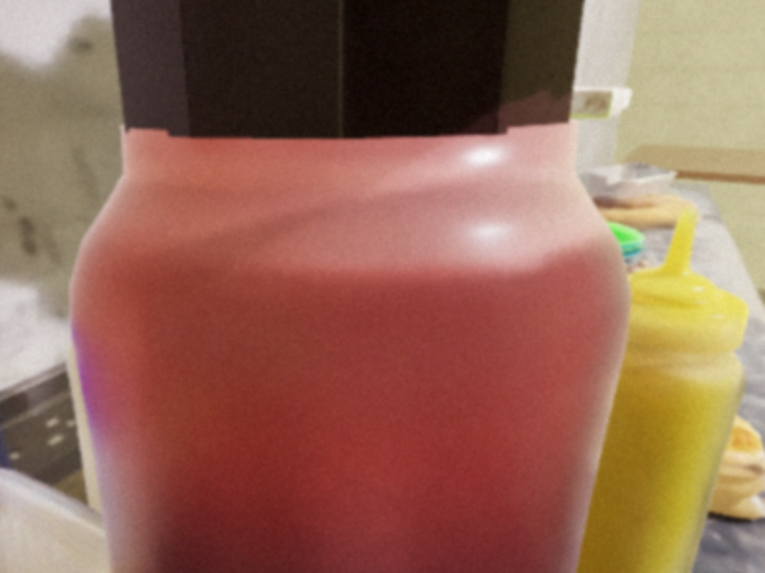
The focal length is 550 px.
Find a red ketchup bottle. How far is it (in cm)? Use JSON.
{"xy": [351, 375], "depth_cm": 4.2}
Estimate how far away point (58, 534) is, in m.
0.266
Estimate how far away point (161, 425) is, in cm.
4.8
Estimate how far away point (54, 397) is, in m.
0.353
